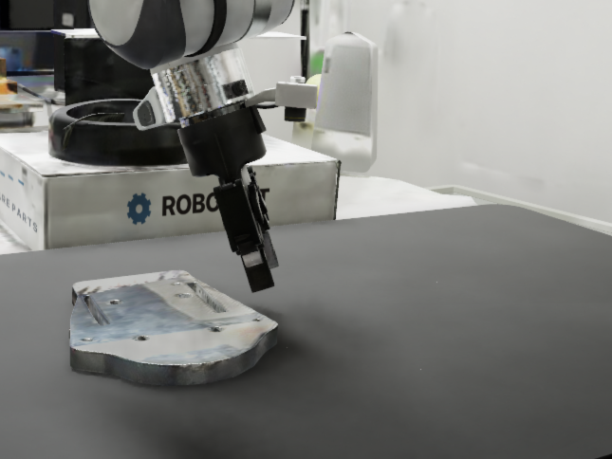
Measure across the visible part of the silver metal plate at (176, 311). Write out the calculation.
Physical size ≈ 18.7 cm
Edge pixels: (69, 328), (277, 328)
Size in the image = 277 − 69 = 208 px
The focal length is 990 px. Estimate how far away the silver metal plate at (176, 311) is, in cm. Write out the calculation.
Depth = focal length × physical size / size in the image = 990 × 18.7 / 208 = 89.0 cm
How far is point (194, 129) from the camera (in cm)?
89.6
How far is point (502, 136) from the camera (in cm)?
257.8
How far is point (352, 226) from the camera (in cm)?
136.6
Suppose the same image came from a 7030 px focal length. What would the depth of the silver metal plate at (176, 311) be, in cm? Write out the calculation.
Depth = focal length × physical size / size in the image = 7030 × 18.7 / 208 = 632.0 cm
